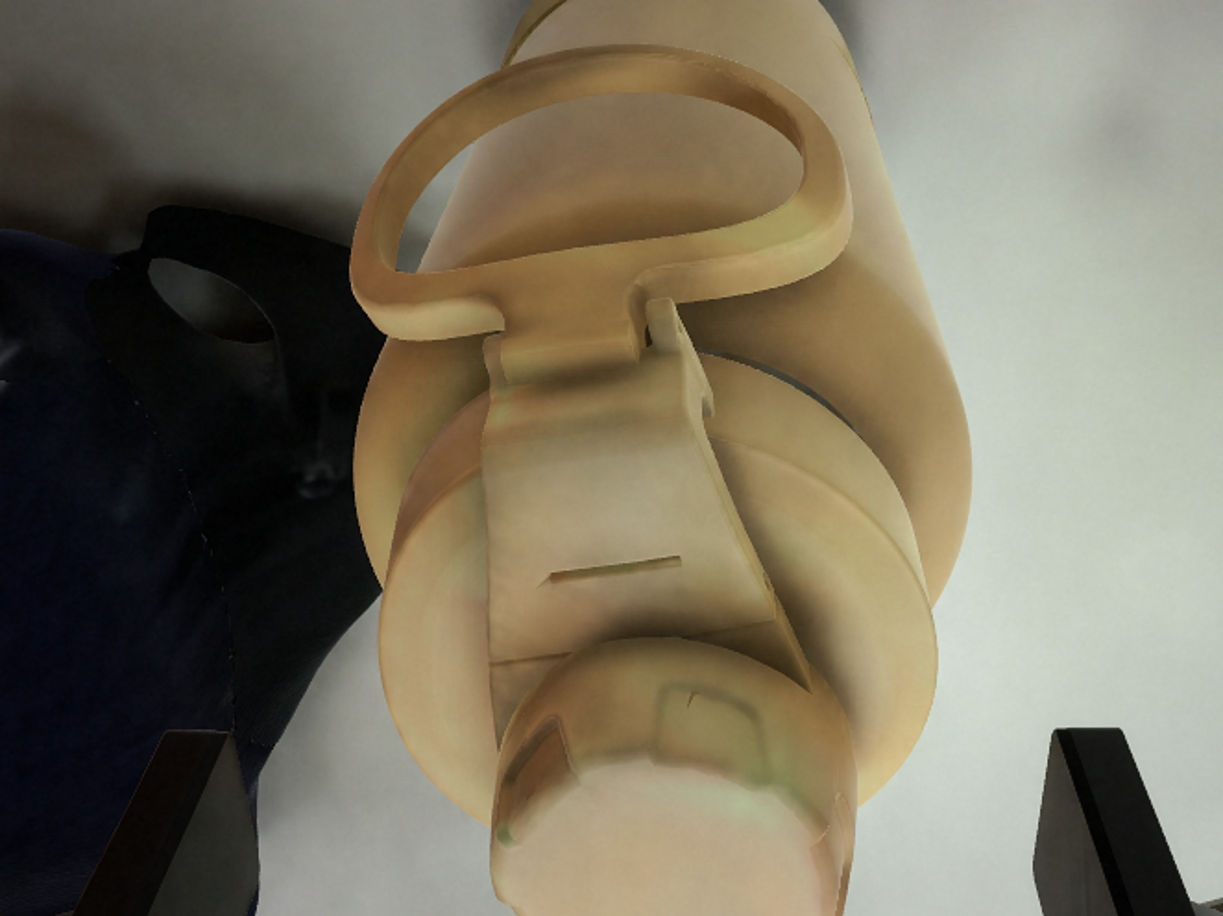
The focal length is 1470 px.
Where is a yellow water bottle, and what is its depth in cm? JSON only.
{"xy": [715, 462], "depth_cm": 16.2}
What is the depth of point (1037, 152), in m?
0.39
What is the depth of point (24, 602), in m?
0.35
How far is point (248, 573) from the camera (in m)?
0.40
